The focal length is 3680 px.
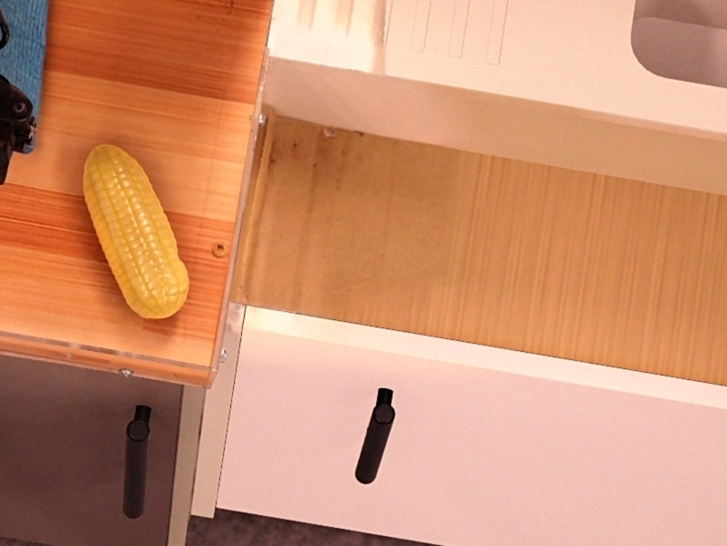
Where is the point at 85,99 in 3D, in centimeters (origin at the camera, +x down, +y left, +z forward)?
(-8.4, 13.5, 178.3)

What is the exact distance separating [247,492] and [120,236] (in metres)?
0.491

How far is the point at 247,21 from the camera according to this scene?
1802 mm

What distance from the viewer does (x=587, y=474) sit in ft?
6.705

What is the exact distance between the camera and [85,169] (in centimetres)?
175.0

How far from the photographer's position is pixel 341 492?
216.5cm

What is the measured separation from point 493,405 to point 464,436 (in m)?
0.070

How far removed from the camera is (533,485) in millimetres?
2083

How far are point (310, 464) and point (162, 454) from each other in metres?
0.152

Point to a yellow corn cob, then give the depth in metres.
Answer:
[130, 237], 1.730 metres

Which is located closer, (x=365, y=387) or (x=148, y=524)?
(x=365, y=387)

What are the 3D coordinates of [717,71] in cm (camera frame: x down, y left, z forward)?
(-10.5, -18.4, 191.7)

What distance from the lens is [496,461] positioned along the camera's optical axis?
6.713 feet

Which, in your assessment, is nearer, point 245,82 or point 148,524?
point 245,82

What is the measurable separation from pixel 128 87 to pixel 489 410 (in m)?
0.294

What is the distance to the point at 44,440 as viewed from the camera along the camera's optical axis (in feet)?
6.544

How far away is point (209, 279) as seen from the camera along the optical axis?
5.777ft

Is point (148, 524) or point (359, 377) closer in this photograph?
point (359, 377)
